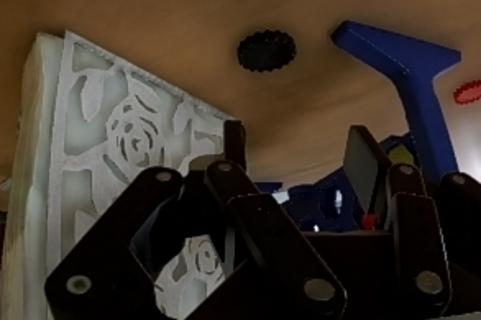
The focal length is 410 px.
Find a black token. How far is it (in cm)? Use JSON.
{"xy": [260, 58], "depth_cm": 21.7}
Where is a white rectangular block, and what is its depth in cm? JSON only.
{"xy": [102, 191], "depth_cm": 17.4}
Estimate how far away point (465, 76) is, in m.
0.268
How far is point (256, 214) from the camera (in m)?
0.095
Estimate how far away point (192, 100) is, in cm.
25.3
